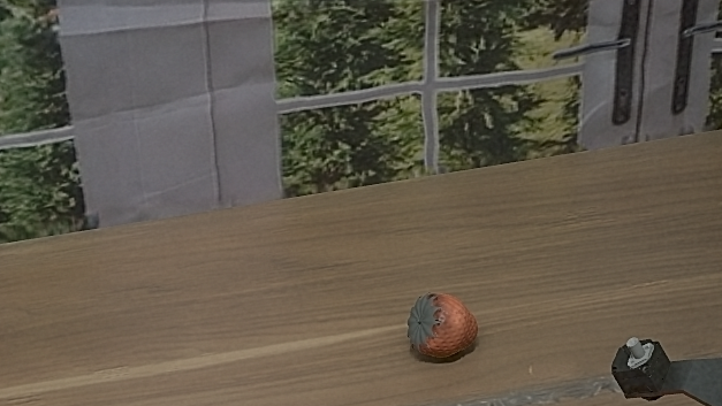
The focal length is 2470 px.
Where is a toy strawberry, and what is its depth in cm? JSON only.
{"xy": [446, 321], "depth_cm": 172.2}
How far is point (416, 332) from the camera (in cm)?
173.8
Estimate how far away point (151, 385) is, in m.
1.752
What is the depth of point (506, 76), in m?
1.858
